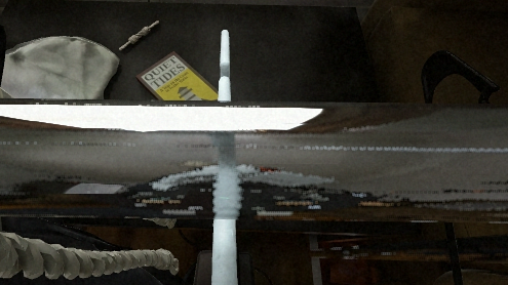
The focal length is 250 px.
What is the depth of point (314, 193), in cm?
3.5
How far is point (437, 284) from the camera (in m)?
0.472
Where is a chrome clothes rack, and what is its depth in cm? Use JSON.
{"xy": [491, 152], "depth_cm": 3.4}
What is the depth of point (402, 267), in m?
0.633
